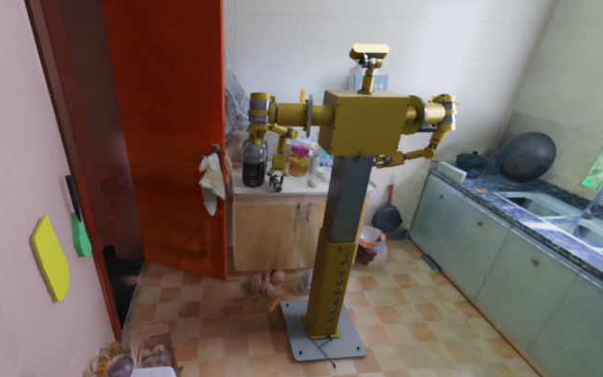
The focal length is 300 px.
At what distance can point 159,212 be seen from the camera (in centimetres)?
202.8

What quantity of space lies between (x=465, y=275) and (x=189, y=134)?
2.23 metres

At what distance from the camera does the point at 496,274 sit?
224.1cm

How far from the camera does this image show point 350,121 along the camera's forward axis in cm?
130.7

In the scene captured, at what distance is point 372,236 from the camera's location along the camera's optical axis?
102.82 inches

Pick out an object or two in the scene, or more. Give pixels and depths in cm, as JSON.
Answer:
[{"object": "large bottle", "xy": [249, 177], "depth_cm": 196.9}, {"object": "hanging white cloth", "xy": [215, 182], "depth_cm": 176.0}, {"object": "orange room door", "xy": [163, 33], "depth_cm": 151.1}]

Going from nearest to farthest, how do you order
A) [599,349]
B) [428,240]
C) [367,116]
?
[367,116]
[599,349]
[428,240]

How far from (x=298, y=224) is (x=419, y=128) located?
3.515 ft

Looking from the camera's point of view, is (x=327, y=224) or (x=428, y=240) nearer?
(x=327, y=224)

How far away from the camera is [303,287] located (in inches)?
87.70

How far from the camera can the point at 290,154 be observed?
7.273 feet

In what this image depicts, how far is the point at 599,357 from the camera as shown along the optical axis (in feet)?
5.69

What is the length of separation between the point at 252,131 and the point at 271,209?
768mm

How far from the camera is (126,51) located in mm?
1570

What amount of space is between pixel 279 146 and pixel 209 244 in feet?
2.84

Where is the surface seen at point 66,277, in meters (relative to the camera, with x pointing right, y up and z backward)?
(-0.932, -0.354, -1.028)

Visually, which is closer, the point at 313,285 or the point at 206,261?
the point at 313,285

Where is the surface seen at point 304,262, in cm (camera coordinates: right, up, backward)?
(-0.3, -57.7, -237.6)
